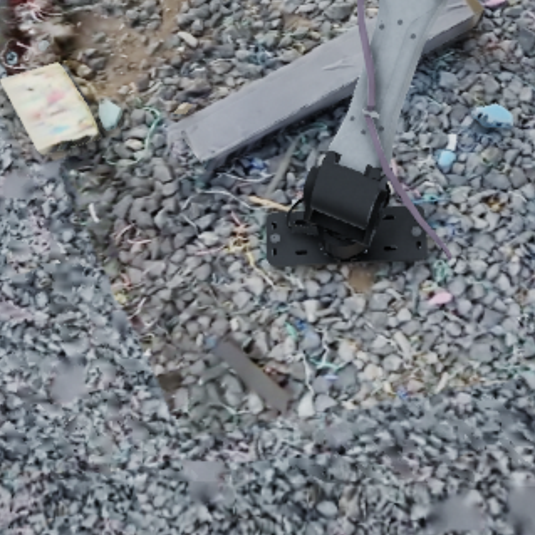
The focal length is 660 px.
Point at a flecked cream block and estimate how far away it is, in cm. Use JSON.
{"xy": [51, 98], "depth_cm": 94.7}
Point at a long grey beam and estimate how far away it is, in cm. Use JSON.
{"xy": [290, 94], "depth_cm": 87.0}
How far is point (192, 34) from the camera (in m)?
0.96
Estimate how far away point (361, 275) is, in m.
0.82
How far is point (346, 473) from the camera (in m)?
0.76
